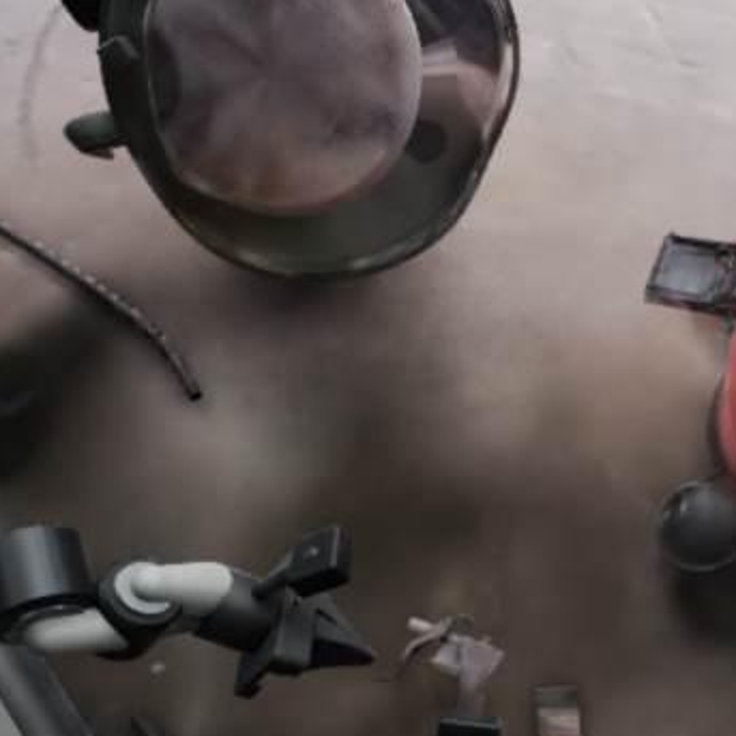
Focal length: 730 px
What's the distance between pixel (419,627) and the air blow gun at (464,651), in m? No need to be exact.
0.04 m

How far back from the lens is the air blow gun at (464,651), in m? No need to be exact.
0.60 m

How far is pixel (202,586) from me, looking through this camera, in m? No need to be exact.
0.53 m

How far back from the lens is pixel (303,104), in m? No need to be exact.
0.52 m

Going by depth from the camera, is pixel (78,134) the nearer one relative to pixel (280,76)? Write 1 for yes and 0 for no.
0

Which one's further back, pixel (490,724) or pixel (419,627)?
Pixel (419,627)

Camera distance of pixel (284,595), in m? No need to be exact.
0.56 m

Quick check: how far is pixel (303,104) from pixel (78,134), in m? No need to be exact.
0.30 m

